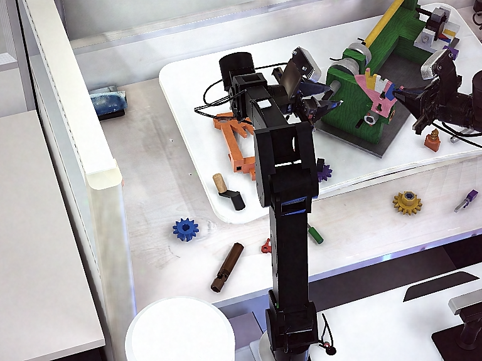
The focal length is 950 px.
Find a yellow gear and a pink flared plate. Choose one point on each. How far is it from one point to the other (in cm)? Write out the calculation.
Yellow gear: at (405, 205), depth ≈ 188.7 cm
Pink flared plate: at (368, 86), depth ≈ 175.3 cm
Gap across the image ≈ 24.5 cm
Depth gap = 188.7 − 175.3 = 13.4 cm
Straight-line distance = √(gap across the image² + depth gap²) = √(24.5² + 13.4²) = 27.9 cm
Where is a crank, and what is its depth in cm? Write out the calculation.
Location: (237, 205)
Edge pixels: (212, 177), (244, 208)
Span in pixels = √((244 − 212)² + (208 − 177)²) = 45 px
Actual span ≈ 8.5 cm
Distance = focal length × actual span / span in pixels = 950 × 8.5 / 45 = 179.4 cm
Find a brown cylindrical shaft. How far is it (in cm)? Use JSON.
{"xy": [235, 257], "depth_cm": 180.0}
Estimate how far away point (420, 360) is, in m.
1.66
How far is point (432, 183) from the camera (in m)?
1.94
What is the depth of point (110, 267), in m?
1.52
